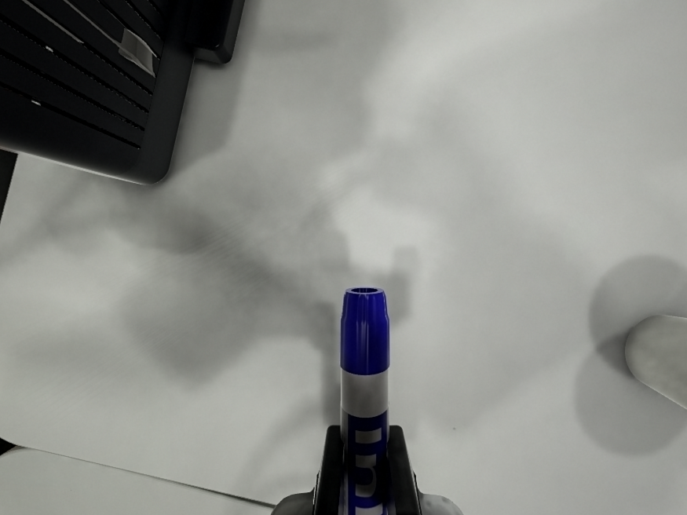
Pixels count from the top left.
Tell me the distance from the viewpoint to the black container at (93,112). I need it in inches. 5
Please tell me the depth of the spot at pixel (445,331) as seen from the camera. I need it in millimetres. 177
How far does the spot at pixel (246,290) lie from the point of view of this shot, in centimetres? 18
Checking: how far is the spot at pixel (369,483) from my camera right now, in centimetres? 9
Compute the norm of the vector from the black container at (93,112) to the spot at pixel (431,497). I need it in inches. 8
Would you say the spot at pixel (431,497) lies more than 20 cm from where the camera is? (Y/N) N
